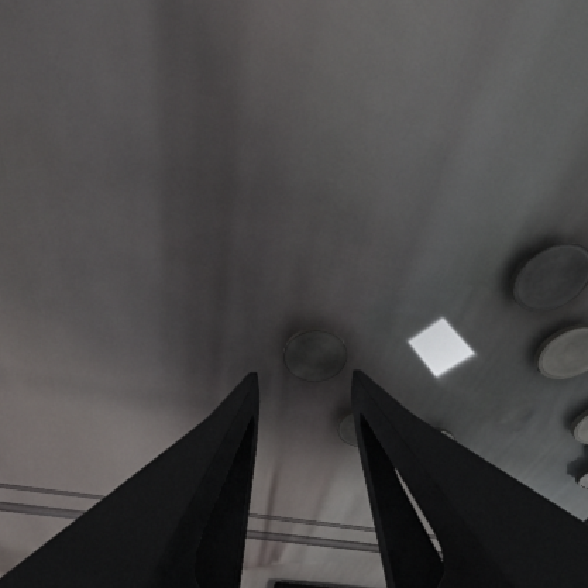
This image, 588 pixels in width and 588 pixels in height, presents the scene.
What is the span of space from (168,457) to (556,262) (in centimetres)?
12.4

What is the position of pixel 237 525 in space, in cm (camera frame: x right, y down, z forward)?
(-1.6, 6.4, 7.2)

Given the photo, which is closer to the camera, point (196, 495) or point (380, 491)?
point (196, 495)

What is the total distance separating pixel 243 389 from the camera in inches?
3.29

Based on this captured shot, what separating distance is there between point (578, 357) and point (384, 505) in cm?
9.8

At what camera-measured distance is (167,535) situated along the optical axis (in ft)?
0.118

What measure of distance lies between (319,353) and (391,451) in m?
0.047

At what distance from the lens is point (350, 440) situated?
12.7 centimetres

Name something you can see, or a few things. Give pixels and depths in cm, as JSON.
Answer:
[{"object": "silver coin", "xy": [305, 361], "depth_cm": 10.8}]

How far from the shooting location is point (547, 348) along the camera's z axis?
0.348 ft

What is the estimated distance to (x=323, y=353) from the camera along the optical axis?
0.107m

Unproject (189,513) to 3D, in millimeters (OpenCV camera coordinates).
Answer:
(-16, 35, 41)

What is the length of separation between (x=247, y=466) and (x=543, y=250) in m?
0.115

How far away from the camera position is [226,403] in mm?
74

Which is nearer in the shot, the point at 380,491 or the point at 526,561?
the point at 526,561

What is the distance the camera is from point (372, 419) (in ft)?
0.249

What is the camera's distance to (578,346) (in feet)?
0.347
